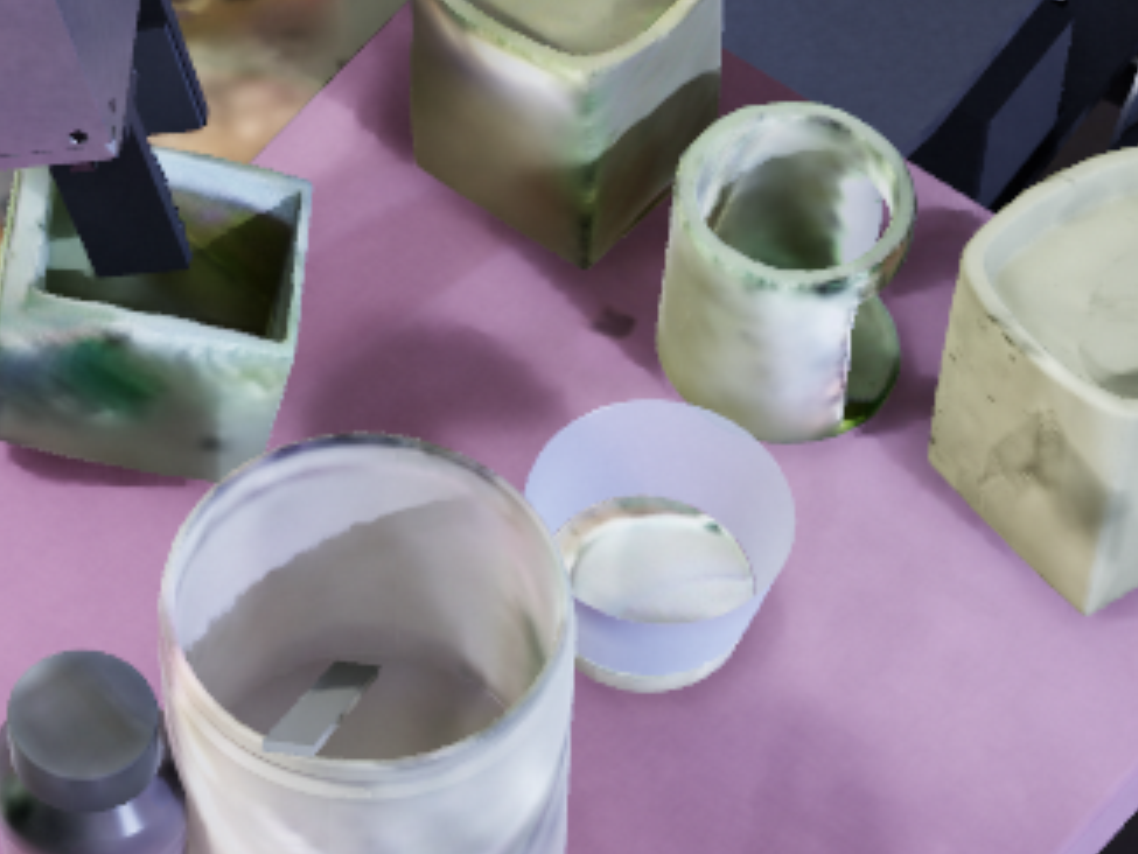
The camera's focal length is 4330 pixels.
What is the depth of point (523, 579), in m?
1.18
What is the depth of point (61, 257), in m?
1.32
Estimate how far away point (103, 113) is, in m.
1.17
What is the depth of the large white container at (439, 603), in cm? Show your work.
Actual size ≈ 10.7 cm
Edges: (164, 722), (569, 722)
Size in pixels = 569 − 164 = 405 px
Distance = focal length × actual size ÷ size in pixels = 4330 × 10.7 ÷ 405 = 114.4 cm
